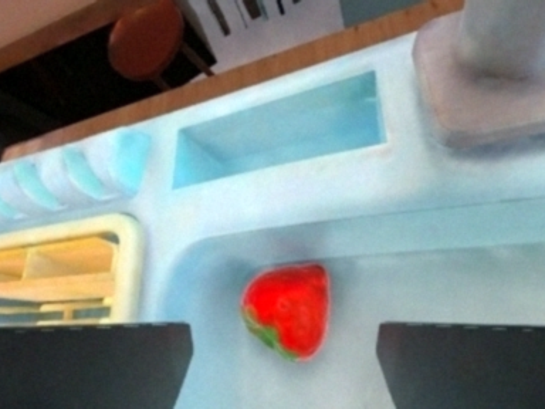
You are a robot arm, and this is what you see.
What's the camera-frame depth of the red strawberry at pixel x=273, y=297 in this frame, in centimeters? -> around 11.8 centimetres
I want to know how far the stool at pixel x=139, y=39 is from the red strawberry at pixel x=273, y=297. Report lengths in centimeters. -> around 102.0 centimetres
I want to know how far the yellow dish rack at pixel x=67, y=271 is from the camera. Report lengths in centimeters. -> around 16.1 centimetres
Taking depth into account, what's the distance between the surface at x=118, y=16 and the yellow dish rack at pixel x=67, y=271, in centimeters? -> around 16.6 centimetres
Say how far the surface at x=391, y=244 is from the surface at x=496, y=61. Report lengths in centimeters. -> around 7.6 centimetres
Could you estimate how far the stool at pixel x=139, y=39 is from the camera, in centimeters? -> around 89.7 centimetres
